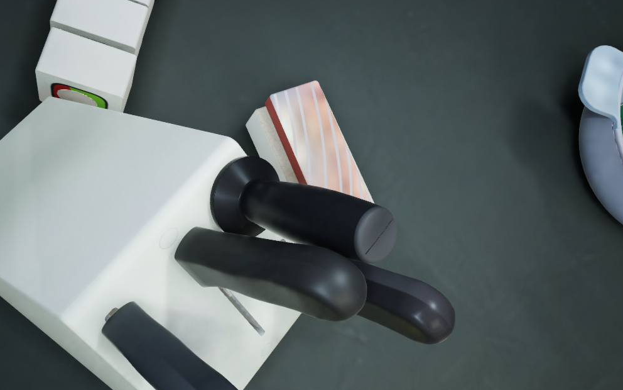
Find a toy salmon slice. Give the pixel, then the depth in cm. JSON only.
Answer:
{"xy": [309, 141], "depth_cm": 31.9}

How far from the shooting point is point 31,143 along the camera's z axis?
267 millimetres

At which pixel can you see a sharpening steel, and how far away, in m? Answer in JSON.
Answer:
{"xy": [325, 216], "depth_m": 0.167}

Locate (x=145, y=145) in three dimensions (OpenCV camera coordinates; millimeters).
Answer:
(-53, -16, 219)

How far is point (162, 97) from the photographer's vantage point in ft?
1.110

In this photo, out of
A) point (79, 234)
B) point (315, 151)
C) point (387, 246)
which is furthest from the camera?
point (315, 151)

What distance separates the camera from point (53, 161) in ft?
0.802

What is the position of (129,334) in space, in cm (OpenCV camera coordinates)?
(-4.5, 3.4, 17.1)

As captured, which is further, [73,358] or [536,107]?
[536,107]

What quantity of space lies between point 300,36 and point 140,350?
24.1cm

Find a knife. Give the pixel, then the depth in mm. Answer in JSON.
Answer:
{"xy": [285, 269], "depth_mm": 160}

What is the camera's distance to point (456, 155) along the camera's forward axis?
1.259 ft

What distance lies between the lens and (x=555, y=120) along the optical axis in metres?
0.411

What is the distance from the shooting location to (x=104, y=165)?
8.78 inches

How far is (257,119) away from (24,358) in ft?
0.482

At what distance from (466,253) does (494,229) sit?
0.023m

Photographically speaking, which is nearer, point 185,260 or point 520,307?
point 185,260

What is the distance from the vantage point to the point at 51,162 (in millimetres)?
245

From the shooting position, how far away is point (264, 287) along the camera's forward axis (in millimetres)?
168

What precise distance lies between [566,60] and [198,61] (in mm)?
227
